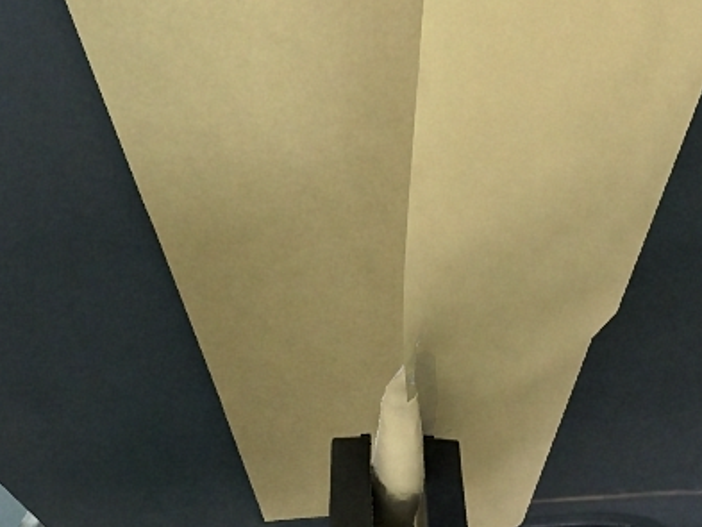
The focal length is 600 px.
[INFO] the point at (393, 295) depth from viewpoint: 25 centimetres.
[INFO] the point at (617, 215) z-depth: 12 centimetres.
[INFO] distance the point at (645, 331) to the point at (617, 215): 17 centimetres.
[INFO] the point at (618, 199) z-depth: 12 centimetres.
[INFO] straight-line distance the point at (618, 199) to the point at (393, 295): 14 centimetres.
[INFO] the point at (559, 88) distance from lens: 8 centimetres.
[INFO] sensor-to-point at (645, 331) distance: 26 centimetres.
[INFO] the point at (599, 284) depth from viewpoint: 13 centimetres.
